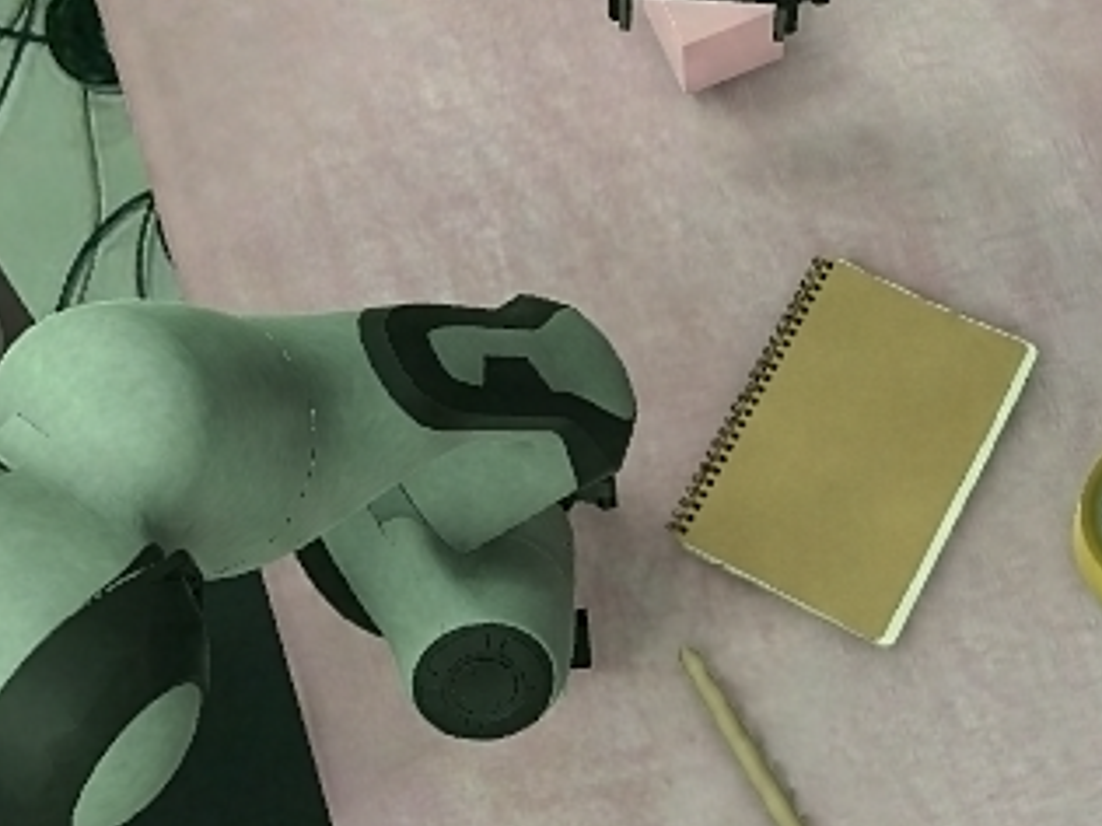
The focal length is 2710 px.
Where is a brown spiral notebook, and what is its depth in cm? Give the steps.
Position in the image: (841, 428)
Endpoints: (775, 594), (923, 299)
Apparent span = √((923 - 775)² + (594 - 299)²) = 330 px
Physical span ≈ 20.9 cm
Distance = focal length · physical span / apparent span = 2710 · 20.9 / 330 = 171.6 cm
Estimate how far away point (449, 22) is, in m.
1.754
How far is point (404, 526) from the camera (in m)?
1.310
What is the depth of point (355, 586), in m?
1.330
